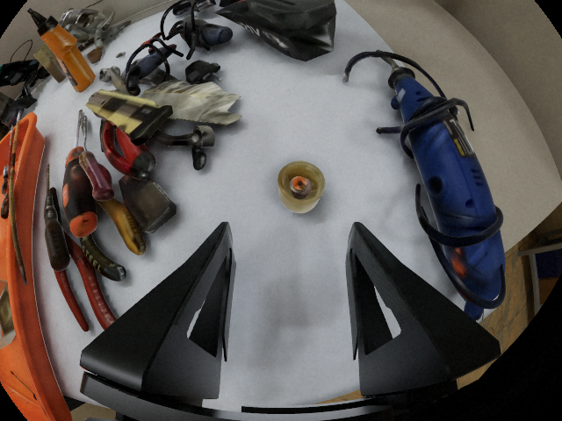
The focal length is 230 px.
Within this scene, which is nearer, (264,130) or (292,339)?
(292,339)

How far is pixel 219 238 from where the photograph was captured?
0.290ft

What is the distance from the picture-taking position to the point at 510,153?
0.601ft

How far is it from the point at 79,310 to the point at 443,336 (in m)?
0.235

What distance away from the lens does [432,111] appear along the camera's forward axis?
10.7 cm

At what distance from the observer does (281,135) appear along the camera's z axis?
17.2 centimetres

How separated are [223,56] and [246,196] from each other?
164 mm

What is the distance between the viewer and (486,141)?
0.185m

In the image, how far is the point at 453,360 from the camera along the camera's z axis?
0.032m

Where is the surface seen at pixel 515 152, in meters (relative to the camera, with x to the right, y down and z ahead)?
(0.323, -0.080, 0.184)

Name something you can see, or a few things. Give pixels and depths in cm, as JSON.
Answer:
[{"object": "translucent yellowish round container", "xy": [284, 183], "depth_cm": 15.5}, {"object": "silver fishing reel", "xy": [98, 32], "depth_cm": 19.7}, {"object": "black orange handled screwdriver", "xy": [79, 183], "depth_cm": 12.6}]

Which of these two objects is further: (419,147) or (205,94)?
(205,94)

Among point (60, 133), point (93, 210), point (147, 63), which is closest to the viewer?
point (93, 210)

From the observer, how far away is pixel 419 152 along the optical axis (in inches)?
5.68

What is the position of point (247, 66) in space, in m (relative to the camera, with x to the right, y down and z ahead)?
(-0.034, -0.145, 0.194)

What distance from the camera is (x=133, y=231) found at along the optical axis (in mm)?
138

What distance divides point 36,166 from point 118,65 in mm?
172

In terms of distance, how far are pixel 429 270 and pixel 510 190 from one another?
17.3cm
